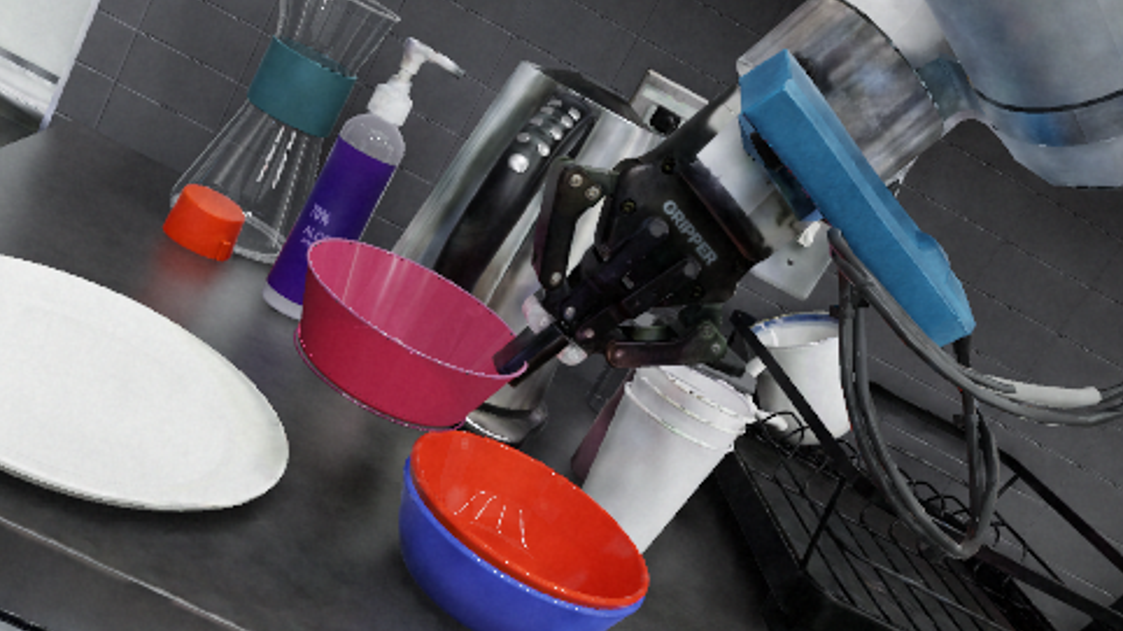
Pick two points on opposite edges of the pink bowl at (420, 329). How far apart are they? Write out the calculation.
Actual size ≈ 9.9 cm
Edges: (305, 293), (498, 389)
Size in pixels = sqrt((498 - 305)^2 + (389 - 293)^2) = 216 px
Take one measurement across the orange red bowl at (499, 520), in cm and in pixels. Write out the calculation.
Actual size ≈ 13.9 cm
Edges: (413, 444), (642, 597)
Size in pixels = sqrt((642 - 413)^2 + (597 - 444)^2) = 275 px
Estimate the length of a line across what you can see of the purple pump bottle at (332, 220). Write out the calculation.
Actual size ≈ 15.4 cm
Edges: (286, 314), (383, 118)
Size in pixels = sqrt((383 - 286)^2 + (314 - 118)^2) = 219 px
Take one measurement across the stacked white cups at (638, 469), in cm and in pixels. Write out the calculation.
Actual size ≈ 6.3 cm
Edges: (601, 447), (688, 498)
Size in pixels = sqrt((688 - 601)^2 + (498 - 447)^2) = 101 px
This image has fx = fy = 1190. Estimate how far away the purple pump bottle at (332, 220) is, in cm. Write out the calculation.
Distance = focal length * actual size / size in pixels = 1190 * 15.4 / 219 = 83.7 cm
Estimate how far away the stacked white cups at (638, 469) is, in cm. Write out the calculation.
Distance = focal length * actual size / size in pixels = 1190 * 6.3 / 101 = 74.2 cm
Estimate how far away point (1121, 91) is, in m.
0.426
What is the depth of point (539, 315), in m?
0.569
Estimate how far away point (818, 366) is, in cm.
98.6
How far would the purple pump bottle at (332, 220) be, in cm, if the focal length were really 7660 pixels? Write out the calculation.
Distance = focal length * actual size / size in pixels = 7660 * 15.4 / 219 = 538.6 cm
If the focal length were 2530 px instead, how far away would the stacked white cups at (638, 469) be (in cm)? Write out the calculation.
Distance = focal length * actual size / size in pixels = 2530 * 6.3 / 101 = 157.8 cm
